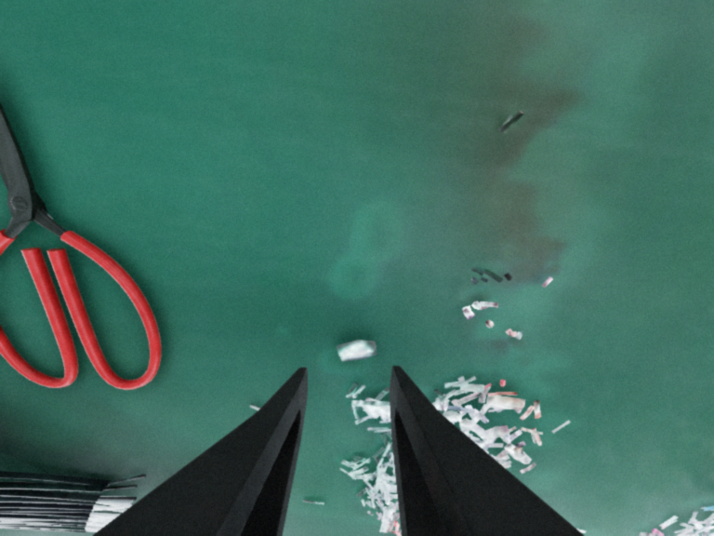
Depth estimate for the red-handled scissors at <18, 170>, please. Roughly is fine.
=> 10cm.
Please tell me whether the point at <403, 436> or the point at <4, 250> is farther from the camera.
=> The point at <4, 250>.
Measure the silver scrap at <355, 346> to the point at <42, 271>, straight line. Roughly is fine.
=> 14cm.
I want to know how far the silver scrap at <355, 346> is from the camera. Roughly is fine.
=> 13cm.
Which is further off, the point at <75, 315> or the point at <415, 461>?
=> The point at <75, 315>.
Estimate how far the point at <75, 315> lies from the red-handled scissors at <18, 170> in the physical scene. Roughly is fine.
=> 6cm.
